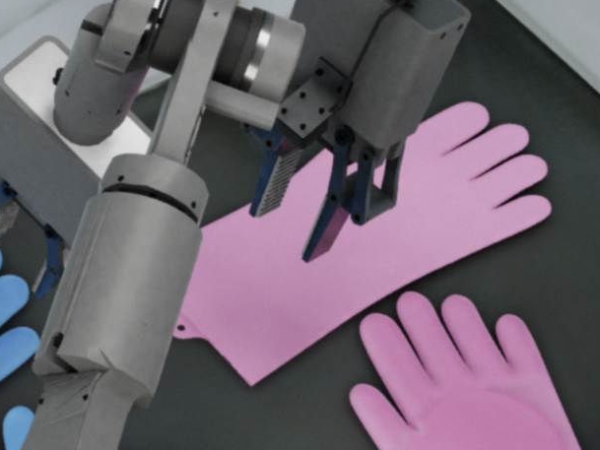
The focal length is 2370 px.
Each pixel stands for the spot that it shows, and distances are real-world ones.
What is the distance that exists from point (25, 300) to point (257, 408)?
174 mm

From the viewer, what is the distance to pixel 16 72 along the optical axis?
4.163 feet

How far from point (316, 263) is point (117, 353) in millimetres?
630

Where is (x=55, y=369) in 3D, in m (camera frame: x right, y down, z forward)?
(-0.111, 0.065, 1.077)

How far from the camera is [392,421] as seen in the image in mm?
1596

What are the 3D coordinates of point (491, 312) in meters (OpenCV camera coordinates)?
(0.136, 0.062, 1.687)

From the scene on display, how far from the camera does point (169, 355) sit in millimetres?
1612

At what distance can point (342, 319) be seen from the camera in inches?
65.03

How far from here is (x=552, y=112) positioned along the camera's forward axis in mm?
1831

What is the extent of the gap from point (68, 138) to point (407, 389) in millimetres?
436

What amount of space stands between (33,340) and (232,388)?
5.38 inches

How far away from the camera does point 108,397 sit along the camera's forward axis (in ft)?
3.490

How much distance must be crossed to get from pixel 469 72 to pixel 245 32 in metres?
0.717

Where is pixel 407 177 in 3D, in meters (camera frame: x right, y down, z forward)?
(0.079, -0.035, 1.745)

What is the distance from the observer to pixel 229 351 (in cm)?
161.9

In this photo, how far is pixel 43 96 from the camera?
4.160 ft

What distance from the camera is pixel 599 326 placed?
5.566 ft

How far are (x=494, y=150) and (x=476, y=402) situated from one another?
240mm
